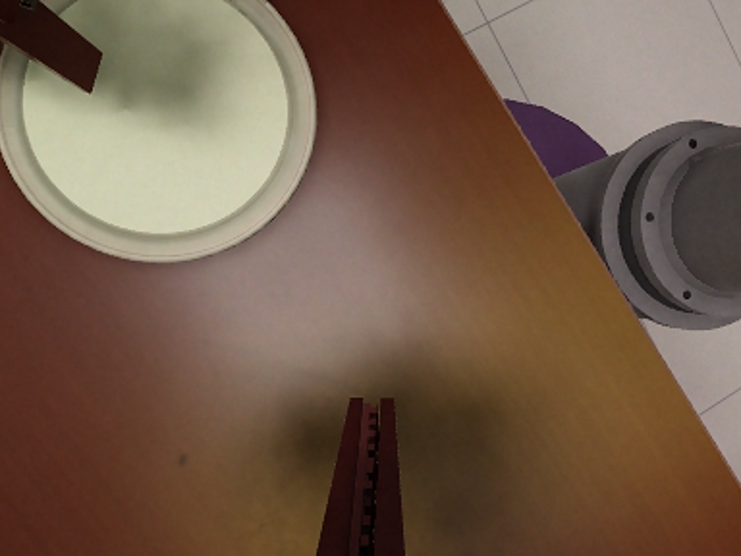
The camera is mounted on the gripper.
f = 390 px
(1) Report the horizontal and vertical correction that brings the gripper in line with point (238, 504). Use inches.
Solution: 3.6 inches to the left, 5.7 inches down
(2) Report the horizontal and vertical correction that brings the gripper in line with point (531, 479). Use inches.
Solution: 3.8 inches to the right, 5.9 inches down
(3) How far across, left or right, is point (514, 396) from the jaws, in inches?
Solution: 3.3 inches to the right
